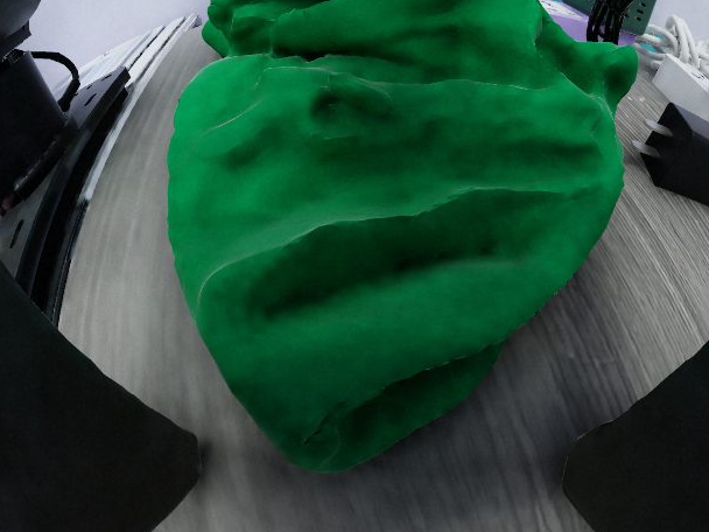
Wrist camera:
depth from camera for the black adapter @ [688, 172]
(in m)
0.081 meters.
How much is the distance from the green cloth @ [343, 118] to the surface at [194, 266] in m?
0.056 meters.
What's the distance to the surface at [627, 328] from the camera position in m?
0.071 meters.
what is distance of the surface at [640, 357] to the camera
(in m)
0.066 meters.
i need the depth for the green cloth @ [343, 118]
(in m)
0.085 meters.
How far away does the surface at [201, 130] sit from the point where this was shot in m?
0.091 meters.
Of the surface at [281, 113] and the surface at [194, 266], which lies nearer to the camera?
The surface at [194, 266].
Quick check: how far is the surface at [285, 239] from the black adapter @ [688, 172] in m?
0.159 meters.
